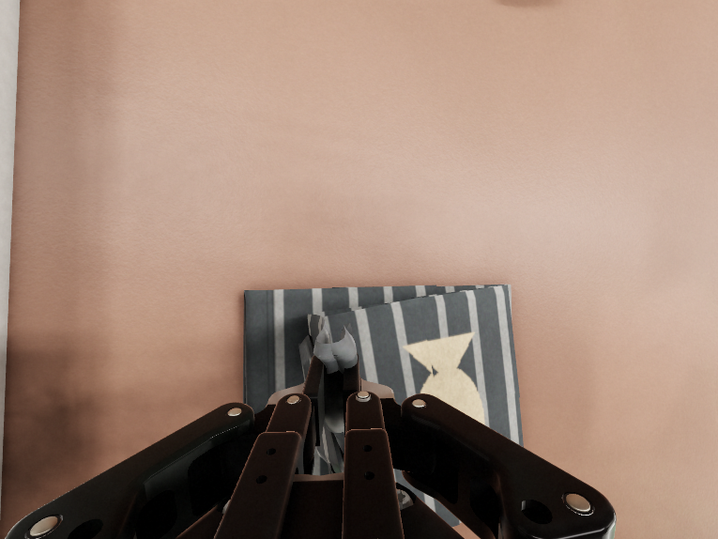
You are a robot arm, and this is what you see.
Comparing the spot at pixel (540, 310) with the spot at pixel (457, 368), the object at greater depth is the spot at pixel (540, 310).
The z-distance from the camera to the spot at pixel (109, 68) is 21.5 centimetres.
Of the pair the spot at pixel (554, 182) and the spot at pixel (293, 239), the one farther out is the spot at pixel (554, 182).
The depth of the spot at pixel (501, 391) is 25.8 centimetres.
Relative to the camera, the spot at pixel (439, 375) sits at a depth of 24.3 centimetres.
